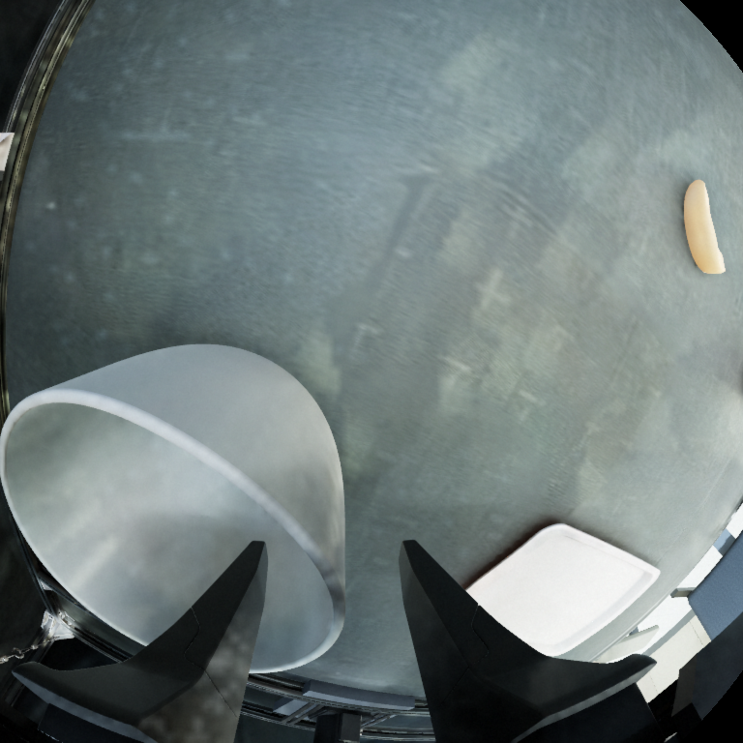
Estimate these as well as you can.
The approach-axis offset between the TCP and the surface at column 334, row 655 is 9 cm.
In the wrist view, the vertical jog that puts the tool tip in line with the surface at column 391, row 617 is 18 cm down.
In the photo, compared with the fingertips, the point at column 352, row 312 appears higher.
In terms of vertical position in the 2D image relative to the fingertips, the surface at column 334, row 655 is further down.
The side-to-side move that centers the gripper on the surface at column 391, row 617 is 5 cm right.
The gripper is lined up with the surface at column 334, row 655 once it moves 0 cm right and 26 cm down.
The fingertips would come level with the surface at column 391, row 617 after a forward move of 9 cm.
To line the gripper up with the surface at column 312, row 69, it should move 1 cm left and 19 cm up.
